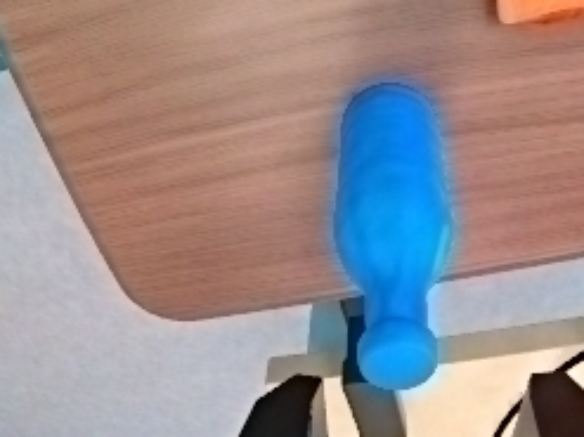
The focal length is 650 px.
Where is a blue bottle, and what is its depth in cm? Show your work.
Pixel: (386, 149)
Opposite edges: (333, 236), (453, 236)
Apparent size = 453 - 333 = 120 px
True size: about 3.0 cm
Distance from the camera = focal length * true size / apparent size = 650 * 3.0 / 120 = 16.2 cm
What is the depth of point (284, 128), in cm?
22.2
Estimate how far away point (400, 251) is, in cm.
15.3
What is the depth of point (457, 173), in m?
0.234
